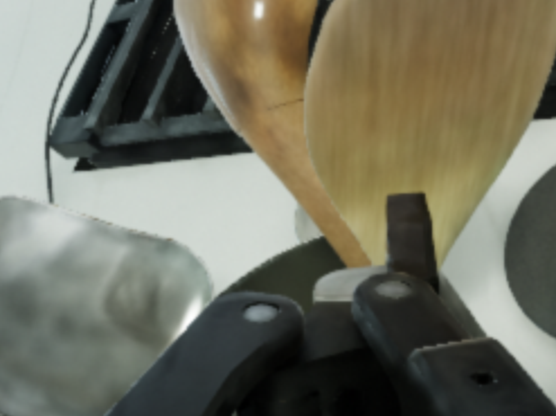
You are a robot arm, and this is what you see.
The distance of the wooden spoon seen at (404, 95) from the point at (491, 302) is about 26.9 centimeters.
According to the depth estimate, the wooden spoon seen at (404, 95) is 19.1 centimeters from the camera.
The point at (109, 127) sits 68.7 centimeters from the camera.
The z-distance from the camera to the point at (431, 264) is 13.8 centimeters.
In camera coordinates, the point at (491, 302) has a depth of 43.9 centimeters.
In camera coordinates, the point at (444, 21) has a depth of 17.8 centimeters.
